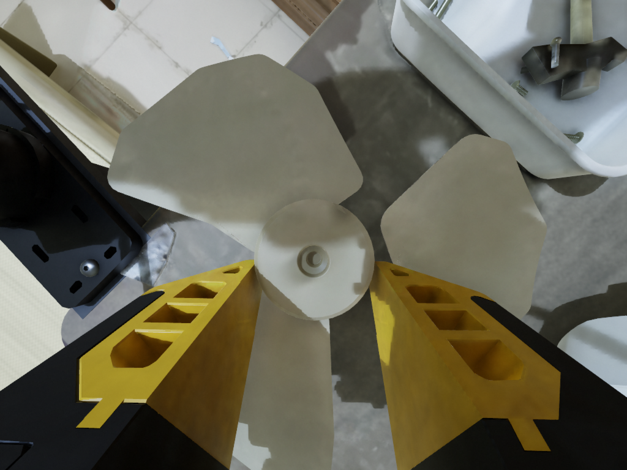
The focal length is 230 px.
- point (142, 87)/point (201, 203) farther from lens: point (142, 87)
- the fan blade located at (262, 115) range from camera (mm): 97
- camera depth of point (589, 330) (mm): 118
